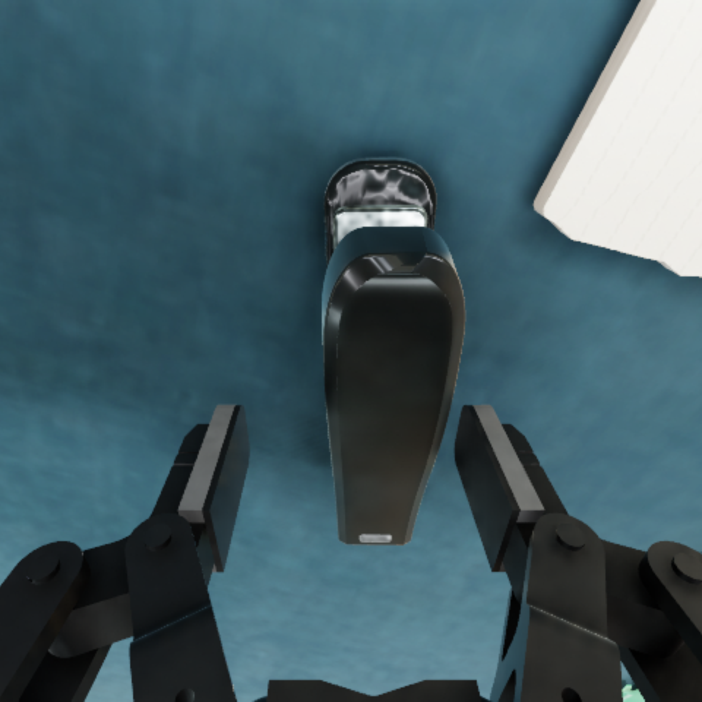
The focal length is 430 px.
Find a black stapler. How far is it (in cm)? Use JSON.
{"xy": [392, 215], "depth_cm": 11.9}
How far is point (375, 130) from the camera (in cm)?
11.6
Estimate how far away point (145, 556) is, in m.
0.079
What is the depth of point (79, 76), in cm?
11.2
